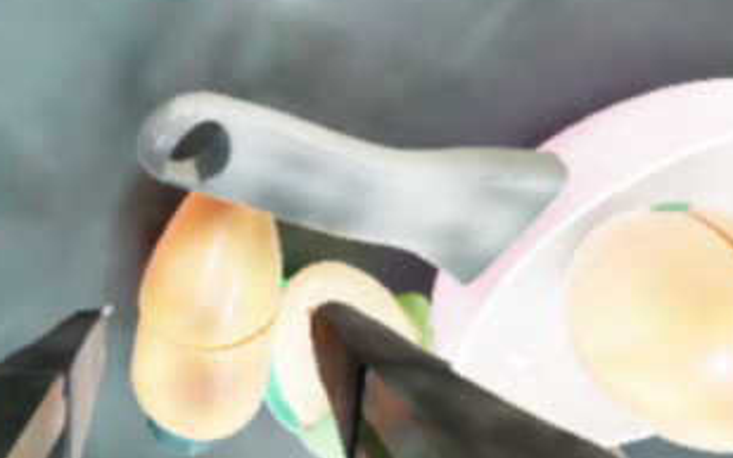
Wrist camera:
In this image, the depth of the orange fruit at x=663, y=274 is roughly 17 centimetres.
The point at x=148, y=392 and the orange carrot at x=233, y=316 are 3 centimetres apart.
The estimated depth of the point at x=587, y=366 from the camera is 19 centimetres.
Measured point to point, the orange fruit at x=663, y=274 and the point at x=577, y=46 are 5 centimetres apart.
The point at x=577, y=46 has a depth from the camera of 17 centimetres.
The camera sees the orange carrot at x=233, y=316 at a depth of 14 centimetres.
The point at x=328, y=328 is at a depth of 13 centimetres.
